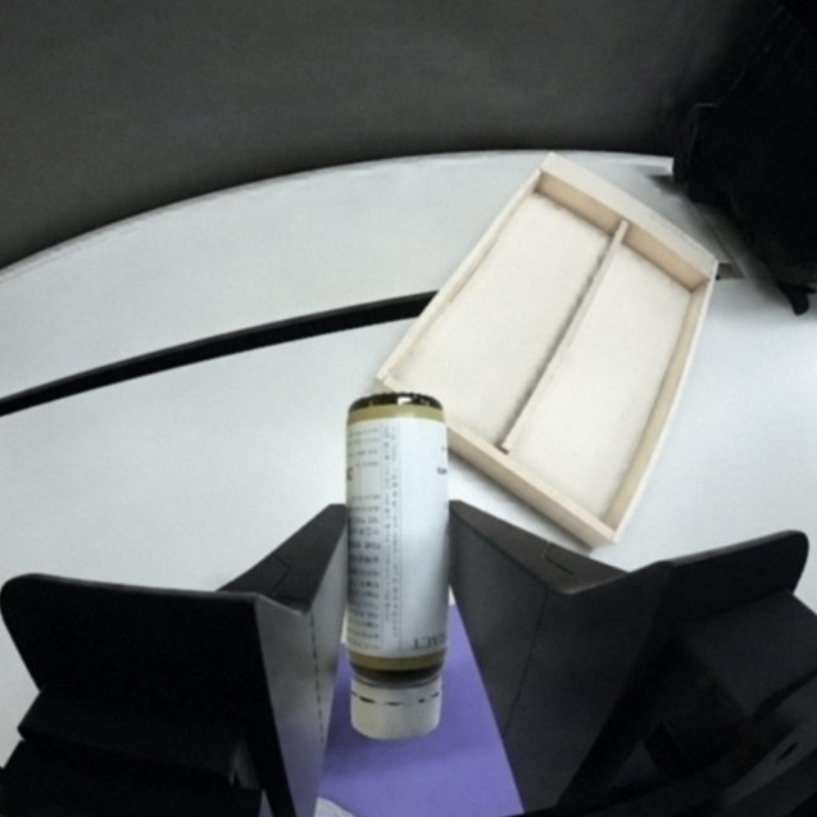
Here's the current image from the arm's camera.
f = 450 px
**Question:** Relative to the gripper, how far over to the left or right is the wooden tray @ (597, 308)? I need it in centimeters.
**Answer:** It's 18.6 cm right.

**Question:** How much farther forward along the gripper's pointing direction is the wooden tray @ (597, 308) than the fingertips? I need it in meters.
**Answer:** 0.221 m ahead.

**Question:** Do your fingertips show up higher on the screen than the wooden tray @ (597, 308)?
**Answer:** No.

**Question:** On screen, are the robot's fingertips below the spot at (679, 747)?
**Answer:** No.

